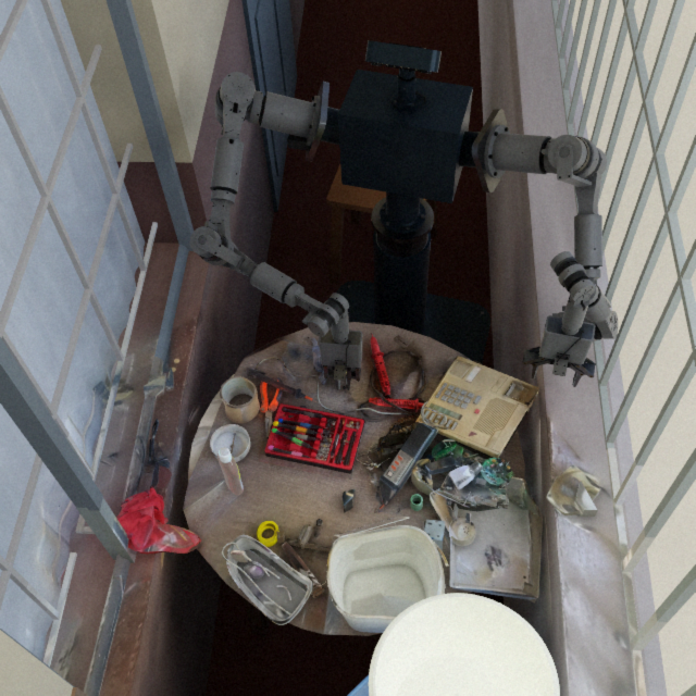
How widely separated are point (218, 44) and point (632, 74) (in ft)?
3.814

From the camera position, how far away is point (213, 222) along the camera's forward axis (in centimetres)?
186.2

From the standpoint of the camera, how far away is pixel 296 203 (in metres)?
3.503

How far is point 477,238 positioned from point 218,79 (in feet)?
4.417

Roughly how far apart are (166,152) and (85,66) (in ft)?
0.878

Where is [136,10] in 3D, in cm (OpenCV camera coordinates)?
(-43.9, -70.1, 177.9)

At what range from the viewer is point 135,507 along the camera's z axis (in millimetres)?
1847

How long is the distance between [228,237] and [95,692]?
3.188 feet

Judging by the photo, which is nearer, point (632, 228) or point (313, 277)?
point (632, 228)

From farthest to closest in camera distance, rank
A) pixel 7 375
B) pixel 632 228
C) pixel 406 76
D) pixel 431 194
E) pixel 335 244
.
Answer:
pixel 335 244 → pixel 431 194 → pixel 406 76 → pixel 632 228 → pixel 7 375

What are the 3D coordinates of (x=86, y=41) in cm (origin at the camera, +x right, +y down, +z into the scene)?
(-56.5, -66.1, 185.1)

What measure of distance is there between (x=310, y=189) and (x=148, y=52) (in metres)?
1.704

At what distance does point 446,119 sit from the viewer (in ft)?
6.165

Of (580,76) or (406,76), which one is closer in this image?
(406,76)

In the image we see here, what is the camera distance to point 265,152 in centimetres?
321.9

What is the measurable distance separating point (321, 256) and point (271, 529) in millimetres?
1610

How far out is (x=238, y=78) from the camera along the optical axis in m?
1.894

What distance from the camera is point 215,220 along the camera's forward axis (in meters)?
1.861

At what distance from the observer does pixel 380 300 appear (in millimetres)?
2445

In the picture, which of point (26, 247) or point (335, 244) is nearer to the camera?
point (26, 247)

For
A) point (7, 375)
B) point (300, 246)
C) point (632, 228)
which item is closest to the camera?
point (7, 375)

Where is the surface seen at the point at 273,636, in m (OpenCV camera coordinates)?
(-0.219, 0.851, 2.525)

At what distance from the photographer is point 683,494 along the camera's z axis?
4.560ft
